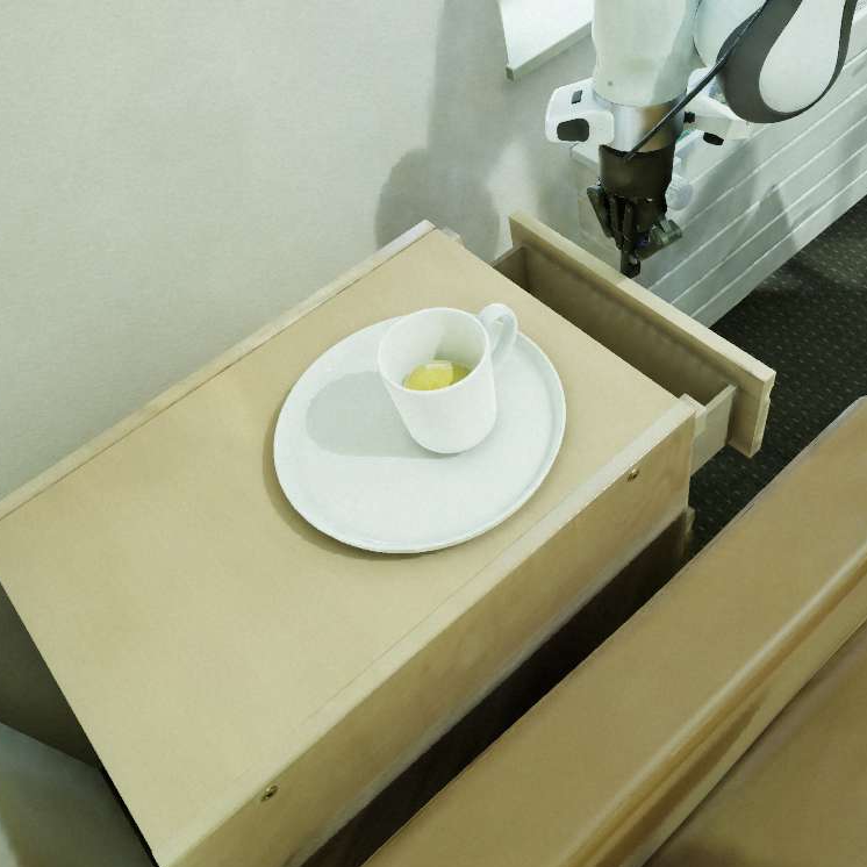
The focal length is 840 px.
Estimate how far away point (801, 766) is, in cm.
82.1
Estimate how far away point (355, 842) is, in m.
0.778
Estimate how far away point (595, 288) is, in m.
0.959
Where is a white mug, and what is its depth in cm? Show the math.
Pixel: (455, 408)
Edges: (443, 308), (454, 451)
Span in the image = √((454 - 443)² + (451 - 308)²) = 143 px
Real span ≈ 12.2 cm
Distance from the camera = focal length × real span / span in the image = 840 × 12.2 / 143 = 71.7 cm
